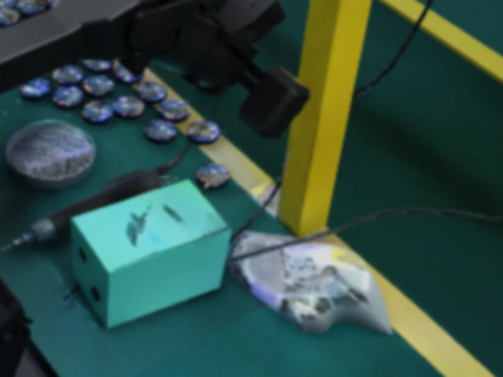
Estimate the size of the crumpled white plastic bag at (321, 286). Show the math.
Physical size ≈ 15.7 cm
Endpoints: (244, 285), (379, 288)
Size in the image = √((379 − 244)² + (288 − 285)²) = 135 px
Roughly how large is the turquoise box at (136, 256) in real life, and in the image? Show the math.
Physical size ≈ 19.6 cm
Endpoints: (74, 278), (228, 226)
Size in the image = √((228 − 74)² + (278 − 226)²) = 163 px
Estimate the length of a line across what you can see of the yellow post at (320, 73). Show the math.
Physical size ≈ 6.3 cm
Endpoints: (299, 69), (354, 81)
Size in the image = √((354 − 299)² + (81 − 69)²) = 56 px
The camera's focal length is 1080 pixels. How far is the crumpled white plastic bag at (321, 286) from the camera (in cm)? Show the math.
Distance from the camera = focal length × physical size ÷ size in the image = 1080 × 15.7 ÷ 135 = 125.6 cm
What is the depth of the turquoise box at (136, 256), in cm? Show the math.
Distance from the camera = focal length × physical size ÷ size in the image = 1080 × 19.6 ÷ 163 = 129.9 cm
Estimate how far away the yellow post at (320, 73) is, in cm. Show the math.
Distance from the camera = focal length × physical size ÷ size in the image = 1080 × 6.3 ÷ 56 = 121.5 cm
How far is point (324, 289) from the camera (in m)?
1.256
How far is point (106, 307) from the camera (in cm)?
121.7
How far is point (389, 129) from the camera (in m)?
1.531
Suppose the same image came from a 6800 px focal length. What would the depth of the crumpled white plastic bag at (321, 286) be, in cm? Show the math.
Distance from the camera = focal length × physical size ÷ size in the image = 6800 × 15.7 ÷ 135 = 790.8 cm
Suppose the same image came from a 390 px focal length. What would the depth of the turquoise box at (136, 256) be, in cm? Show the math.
Distance from the camera = focal length × physical size ÷ size in the image = 390 × 19.6 ÷ 163 = 46.9 cm
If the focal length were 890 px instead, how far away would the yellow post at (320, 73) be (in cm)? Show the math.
Distance from the camera = focal length × physical size ÷ size in the image = 890 × 6.3 ÷ 56 = 100.1 cm
